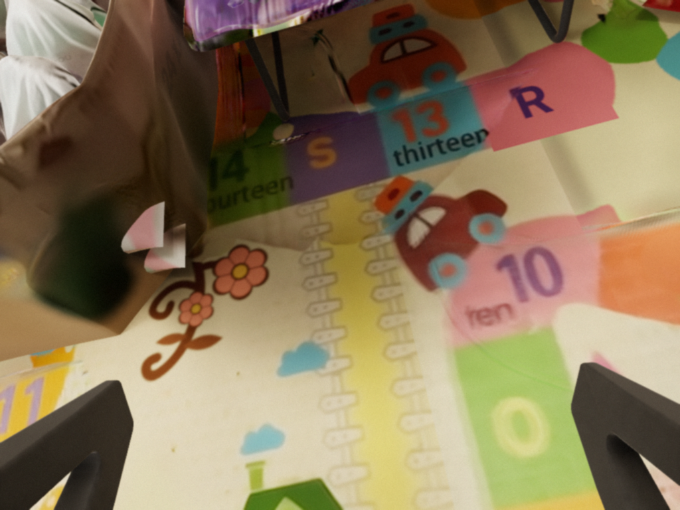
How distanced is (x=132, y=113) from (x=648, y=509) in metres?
0.468

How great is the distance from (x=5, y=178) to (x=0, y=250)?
0.056m

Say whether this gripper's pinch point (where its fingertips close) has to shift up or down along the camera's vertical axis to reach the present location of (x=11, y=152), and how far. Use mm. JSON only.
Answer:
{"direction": "up", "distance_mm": 109}

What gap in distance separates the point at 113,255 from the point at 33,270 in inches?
3.52

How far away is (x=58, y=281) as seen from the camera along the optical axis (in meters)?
0.458

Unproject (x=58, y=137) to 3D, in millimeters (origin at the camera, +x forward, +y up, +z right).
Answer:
(400, 94, -225)

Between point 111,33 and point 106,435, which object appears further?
point 111,33

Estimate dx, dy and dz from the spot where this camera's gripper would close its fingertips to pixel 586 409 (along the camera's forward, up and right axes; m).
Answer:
(-0.005, -0.002, 0.050)

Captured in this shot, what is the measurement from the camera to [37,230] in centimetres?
41.4

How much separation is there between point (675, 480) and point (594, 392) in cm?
2.4

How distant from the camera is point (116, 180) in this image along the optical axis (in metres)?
0.470

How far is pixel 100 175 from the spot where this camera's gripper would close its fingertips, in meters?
0.418

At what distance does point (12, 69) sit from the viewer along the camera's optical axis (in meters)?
0.427

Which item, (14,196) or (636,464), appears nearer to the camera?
(636,464)

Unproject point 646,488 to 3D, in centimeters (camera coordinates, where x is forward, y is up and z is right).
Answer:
(9.3, -4.3, 5.7)

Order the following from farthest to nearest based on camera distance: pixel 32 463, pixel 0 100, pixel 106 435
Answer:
pixel 0 100 → pixel 106 435 → pixel 32 463

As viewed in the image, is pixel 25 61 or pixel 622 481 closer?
pixel 622 481

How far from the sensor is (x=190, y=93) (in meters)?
0.618

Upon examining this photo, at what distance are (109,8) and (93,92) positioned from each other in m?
0.097

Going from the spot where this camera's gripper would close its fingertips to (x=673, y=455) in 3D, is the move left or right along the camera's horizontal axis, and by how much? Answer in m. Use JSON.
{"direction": "right", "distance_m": 0.050}

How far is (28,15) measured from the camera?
44.6 centimetres

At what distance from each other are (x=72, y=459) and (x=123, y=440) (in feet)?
0.064

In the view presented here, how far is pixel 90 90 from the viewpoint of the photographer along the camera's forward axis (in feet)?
1.308

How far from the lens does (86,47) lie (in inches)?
18.01

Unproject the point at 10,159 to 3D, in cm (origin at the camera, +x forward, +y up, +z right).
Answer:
(38.6, 7.4, -25.3)

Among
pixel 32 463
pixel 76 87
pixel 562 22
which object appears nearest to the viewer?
pixel 32 463

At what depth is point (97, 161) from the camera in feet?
1.453
